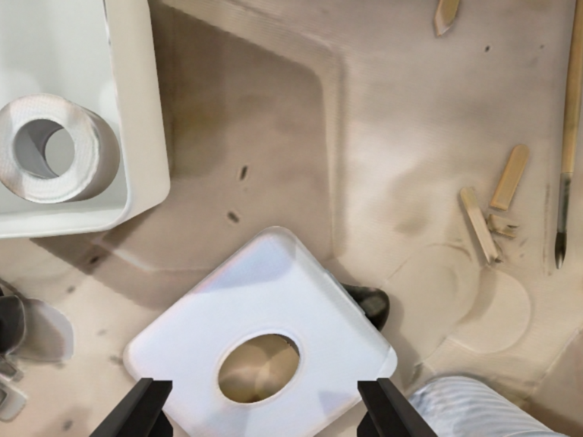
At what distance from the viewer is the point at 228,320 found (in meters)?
0.193

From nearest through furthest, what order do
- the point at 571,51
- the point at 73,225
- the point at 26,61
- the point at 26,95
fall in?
the point at 73,225
the point at 26,95
the point at 26,61
the point at 571,51

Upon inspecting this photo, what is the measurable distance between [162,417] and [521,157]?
24.5 centimetres

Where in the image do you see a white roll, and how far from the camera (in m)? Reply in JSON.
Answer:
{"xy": [29, 124], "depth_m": 0.163}

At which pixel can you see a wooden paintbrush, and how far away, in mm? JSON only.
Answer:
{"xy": [580, 44], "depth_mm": 217}

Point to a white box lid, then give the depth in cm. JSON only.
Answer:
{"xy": [302, 294], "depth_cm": 19.5}

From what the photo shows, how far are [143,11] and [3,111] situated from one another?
3.36 inches

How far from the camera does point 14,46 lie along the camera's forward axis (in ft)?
0.597

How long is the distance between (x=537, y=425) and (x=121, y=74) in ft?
0.847

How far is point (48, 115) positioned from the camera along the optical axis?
161 mm

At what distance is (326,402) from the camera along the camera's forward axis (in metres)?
0.206

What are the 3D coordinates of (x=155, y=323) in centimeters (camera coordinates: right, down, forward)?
(-8.1, 6.2, 19.7)

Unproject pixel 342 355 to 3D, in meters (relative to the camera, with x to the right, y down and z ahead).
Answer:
(0.029, 0.080, 0.202)

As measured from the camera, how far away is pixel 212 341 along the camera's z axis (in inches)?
7.64

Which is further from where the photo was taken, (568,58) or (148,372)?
(568,58)

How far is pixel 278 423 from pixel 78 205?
17.7 centimetres

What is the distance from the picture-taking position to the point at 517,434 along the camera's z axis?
0.171 m

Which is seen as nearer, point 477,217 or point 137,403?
point 137,403

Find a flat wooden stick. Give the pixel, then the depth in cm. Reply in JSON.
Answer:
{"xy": [508, 174], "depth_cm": 22.6}

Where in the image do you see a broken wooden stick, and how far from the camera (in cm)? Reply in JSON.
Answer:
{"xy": [469, 196], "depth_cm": 22.4}

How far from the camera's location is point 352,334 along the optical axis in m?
0.202

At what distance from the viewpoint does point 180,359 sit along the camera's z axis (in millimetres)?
197
